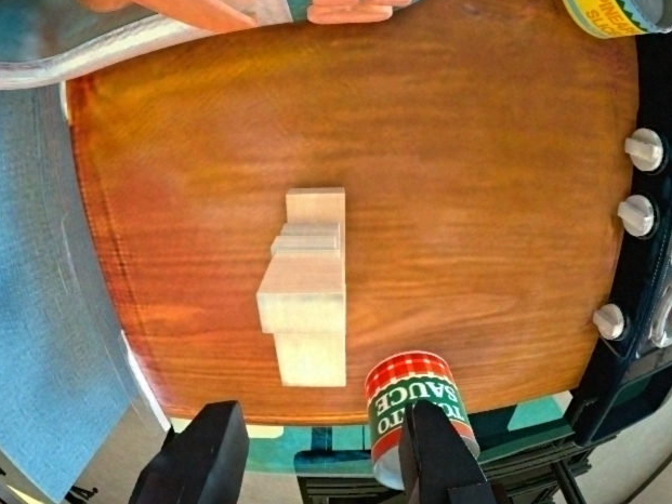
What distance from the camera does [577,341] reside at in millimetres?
230

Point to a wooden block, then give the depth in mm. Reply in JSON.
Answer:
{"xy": [298, 292], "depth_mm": 107}

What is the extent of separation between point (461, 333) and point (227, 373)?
0.180 m

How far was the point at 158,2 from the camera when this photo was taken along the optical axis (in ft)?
0.227

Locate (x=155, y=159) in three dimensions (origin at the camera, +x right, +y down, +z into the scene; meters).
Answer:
(-0.108, -0.055, 0.171)

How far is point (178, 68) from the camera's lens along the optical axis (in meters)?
0.150

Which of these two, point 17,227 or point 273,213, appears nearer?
point 273,213

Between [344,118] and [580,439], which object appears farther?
[580,439]

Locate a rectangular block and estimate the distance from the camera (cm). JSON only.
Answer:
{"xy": [289, 228], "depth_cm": 16.3}

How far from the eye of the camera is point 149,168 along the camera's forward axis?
0.173m

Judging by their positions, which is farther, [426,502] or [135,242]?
[135,242]

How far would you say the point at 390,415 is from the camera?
0.181 meters

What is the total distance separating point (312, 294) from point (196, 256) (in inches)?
4.79

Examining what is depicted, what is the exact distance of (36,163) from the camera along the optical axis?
238 mm

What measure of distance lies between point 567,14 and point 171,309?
1.095 feet

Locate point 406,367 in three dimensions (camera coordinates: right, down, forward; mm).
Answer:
(48, 78, 211)

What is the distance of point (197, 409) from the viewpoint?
10.08 inches

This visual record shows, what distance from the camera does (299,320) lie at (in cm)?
11.0

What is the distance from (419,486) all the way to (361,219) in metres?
0.145
